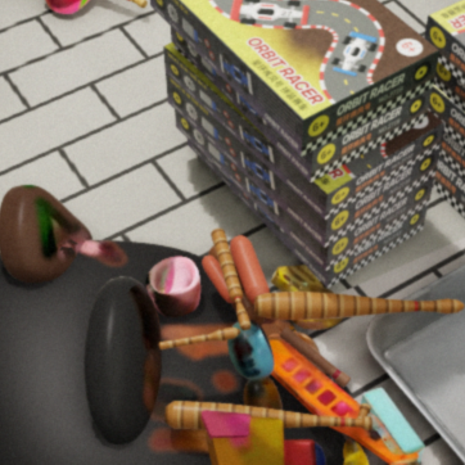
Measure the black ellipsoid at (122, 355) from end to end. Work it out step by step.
Physical size: about 15.0 cm
Endpoints: (122, 276), (122, 444)
Apparent size = 444 - 276 = 168 px
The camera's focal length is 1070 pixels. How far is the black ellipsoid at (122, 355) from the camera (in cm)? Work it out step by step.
Depth = focal length * physical size / apparent size = 1070 * 15.0 / 168 = 95.5 cm
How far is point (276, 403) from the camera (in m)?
0.897
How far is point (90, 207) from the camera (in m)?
1.078
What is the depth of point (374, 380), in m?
0.943
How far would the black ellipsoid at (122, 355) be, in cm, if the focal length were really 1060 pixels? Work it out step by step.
Depth = focal length * physical size / apparent size = 1060 * 15.0 / 168 = 94.6 cm
